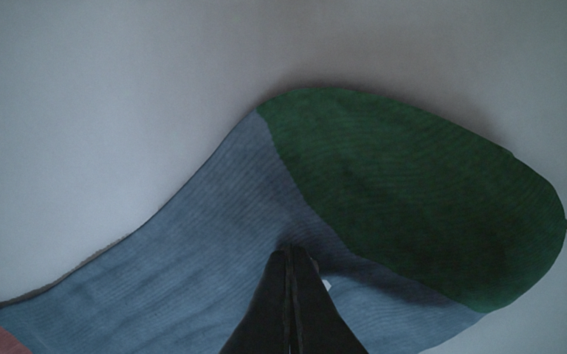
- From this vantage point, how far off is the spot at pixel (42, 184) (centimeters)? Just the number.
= 10.0
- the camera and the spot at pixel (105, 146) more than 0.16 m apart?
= No
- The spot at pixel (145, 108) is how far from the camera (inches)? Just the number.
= 3.4
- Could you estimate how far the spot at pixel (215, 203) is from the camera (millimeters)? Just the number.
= 91
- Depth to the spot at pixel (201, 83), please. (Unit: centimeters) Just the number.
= 8.2
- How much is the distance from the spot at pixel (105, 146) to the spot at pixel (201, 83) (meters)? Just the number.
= 0.035
